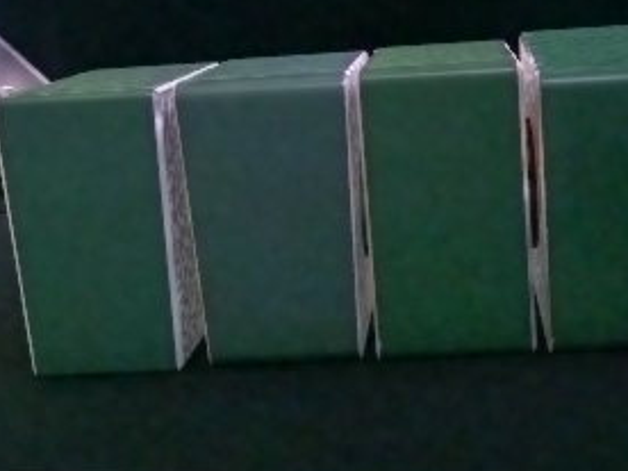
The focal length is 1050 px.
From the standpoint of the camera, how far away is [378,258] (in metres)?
0.133

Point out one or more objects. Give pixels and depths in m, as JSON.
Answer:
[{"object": "sushi slice", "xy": [433, 162], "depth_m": 0.128}]

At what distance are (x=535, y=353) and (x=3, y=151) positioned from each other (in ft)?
0.237

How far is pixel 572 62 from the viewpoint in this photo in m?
0.128

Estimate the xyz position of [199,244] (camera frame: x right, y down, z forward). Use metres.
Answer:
(-0.014, 0.001, 0.135)

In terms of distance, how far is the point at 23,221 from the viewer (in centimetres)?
13.8

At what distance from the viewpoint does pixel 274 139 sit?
0.130 metres

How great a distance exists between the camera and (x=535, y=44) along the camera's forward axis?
0.143m

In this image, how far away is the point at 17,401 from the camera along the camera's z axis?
0.139 metres

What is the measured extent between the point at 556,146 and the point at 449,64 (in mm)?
16

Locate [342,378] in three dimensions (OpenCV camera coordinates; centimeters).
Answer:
(0.4, 1.8, 13.4)

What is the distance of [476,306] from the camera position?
133mm

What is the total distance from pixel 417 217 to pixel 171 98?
3.6 centimetres

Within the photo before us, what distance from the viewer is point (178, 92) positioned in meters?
0.130

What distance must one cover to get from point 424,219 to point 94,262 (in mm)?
43
